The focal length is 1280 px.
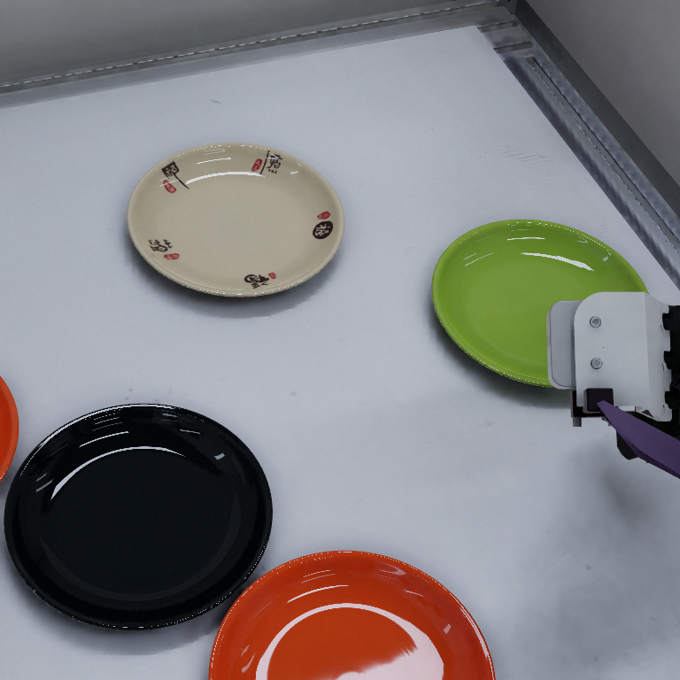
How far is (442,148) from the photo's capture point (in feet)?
3.212

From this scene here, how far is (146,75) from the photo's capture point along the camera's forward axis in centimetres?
102.1

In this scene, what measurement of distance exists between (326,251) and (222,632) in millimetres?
295

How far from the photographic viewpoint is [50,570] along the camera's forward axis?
709 mm

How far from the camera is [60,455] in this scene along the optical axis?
2.477 ft

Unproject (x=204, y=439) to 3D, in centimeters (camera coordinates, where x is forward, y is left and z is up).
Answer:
(77.1, 8.2, -6.0)

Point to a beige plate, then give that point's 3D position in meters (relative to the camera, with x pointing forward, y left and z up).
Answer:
(266, 215), at (0.907, 0.052, 0.088)

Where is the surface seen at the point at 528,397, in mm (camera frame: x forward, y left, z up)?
(829, -122, -37)

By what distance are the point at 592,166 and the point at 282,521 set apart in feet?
1.371

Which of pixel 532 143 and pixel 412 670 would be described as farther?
pixel 532 143

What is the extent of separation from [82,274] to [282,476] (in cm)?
20.8

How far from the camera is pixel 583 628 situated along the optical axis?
725 millimetres

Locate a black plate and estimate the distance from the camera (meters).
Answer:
[173,549], 0.727 meters

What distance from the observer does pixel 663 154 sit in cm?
100.6

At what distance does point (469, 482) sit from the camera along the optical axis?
2.566 feet

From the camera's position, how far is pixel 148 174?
2.964 ft

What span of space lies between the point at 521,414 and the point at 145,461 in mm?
239

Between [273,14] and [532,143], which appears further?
[273,14]

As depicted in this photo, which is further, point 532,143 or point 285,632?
point 532,143
